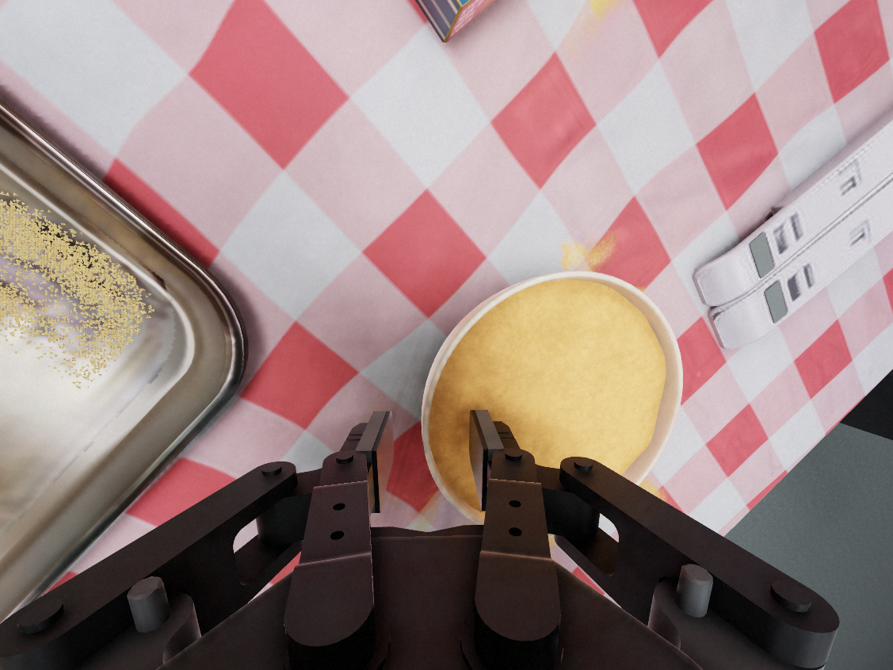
Operator: Distance the end effector must still advance to draw even with the long white slab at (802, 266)? (in cm) No need to be exact.
Robot: About 9 centimeters.
Operator: fingertips to the spot at (614, 243), full move in tool frame pls
(in cm) No need to be exact.
Robot: I'd say 10 centimeters right, 8 centimeters up and 7 centimeters forward.
Operator: To center the gripper on the long white slab, go left or right?
Robot: right
Operator: Sideways move to line up with the spot at (690, 361), please. (in cm) No need to be exact.
Robot: I'd say 16 centimeters right.
Operator: tcp to the spot at (690, 361) along the approach axis, how far
(in cm) No need to be exact.
Robot: Roughly 9 centimeters ahead of the tips.
